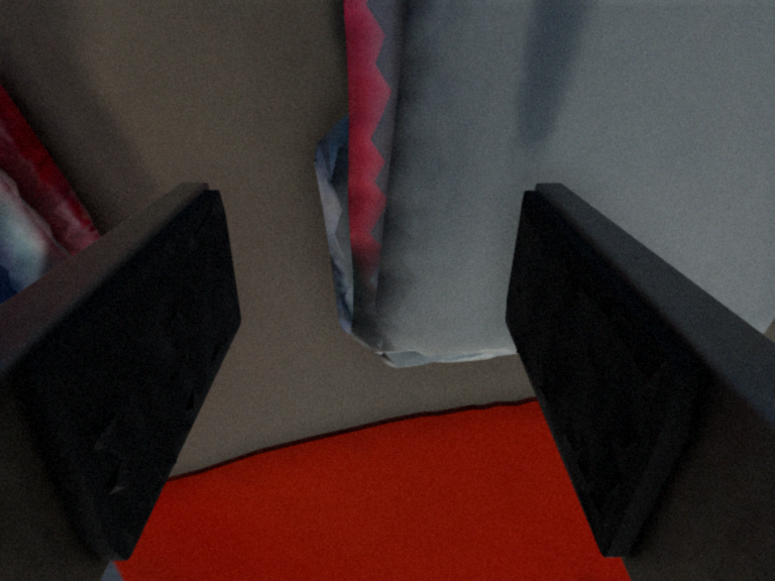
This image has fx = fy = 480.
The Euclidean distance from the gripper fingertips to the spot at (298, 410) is 11.8 centimetres.
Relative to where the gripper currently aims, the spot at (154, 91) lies 5.8 centimetres left and 1.8 centimetres up.
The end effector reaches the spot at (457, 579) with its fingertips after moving 3.6 centimetres right, 19.5 centimetres down and 6.0 centimetres forward.
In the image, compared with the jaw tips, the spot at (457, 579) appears lower.
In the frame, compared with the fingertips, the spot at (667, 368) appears lower.
